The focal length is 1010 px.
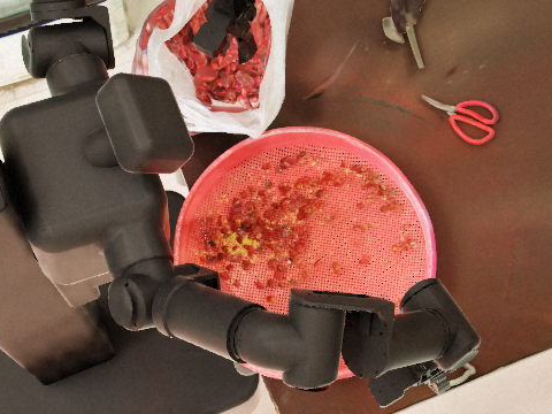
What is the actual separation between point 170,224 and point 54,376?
46.0cm

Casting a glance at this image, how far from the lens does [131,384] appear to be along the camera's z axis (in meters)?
2.376

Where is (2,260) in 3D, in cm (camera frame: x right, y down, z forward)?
(-42.9, 8.4, 160.4)

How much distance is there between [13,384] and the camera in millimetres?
2377

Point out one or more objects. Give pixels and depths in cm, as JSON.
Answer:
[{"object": "red handled scissors", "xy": [452, 117], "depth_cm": 213.5}, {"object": "red perforated tray", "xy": [205, 183], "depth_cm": 203.8}]

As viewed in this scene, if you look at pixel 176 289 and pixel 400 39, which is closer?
pixel 176 289

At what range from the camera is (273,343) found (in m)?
1.326

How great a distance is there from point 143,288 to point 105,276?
0.328 m

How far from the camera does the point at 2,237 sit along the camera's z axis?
1.525 meters

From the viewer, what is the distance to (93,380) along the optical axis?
2.380 meters

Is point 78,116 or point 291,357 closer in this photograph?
point 291,357

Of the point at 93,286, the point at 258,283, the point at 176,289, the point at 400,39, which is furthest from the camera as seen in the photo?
the point at 400,39

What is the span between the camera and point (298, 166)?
2102 mm

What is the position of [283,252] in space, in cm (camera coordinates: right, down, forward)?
(1.5, 9.1, 203.1)

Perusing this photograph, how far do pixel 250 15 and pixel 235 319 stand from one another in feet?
2.269

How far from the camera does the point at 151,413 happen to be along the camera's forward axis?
7.718 ft

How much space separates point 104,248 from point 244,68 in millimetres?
653

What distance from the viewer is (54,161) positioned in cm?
155.1
